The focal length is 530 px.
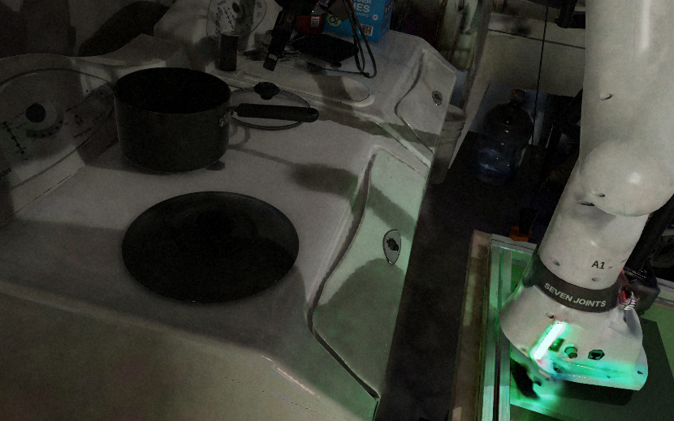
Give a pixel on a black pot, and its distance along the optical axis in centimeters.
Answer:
[162, 103], 101.1 centimeters

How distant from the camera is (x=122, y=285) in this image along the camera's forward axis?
0.70 meters

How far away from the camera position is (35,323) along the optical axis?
0.71 m

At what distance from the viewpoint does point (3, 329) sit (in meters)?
0.73

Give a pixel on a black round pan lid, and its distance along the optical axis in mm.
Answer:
(245, 241), 773 mm

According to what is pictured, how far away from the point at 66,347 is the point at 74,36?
923mm

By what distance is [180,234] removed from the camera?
2.517 feet

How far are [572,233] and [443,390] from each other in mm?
1162

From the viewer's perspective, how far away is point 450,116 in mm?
2628

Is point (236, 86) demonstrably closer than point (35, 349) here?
No

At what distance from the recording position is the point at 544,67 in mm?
2407

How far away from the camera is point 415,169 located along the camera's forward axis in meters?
1.16

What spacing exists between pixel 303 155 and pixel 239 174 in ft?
0.46

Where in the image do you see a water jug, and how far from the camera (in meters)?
(503, 143), 2.616 meters

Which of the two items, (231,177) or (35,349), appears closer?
(35,349)

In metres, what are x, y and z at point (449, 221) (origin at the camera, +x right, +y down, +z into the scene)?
(0.524, 0.052, 2.447)

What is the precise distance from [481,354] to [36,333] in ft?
2.06

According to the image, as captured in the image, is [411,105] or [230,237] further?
[411,105]

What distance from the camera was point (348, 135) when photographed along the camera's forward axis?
3.624ft

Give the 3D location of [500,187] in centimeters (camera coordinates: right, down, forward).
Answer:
(86.4, -12.0, 275.2)
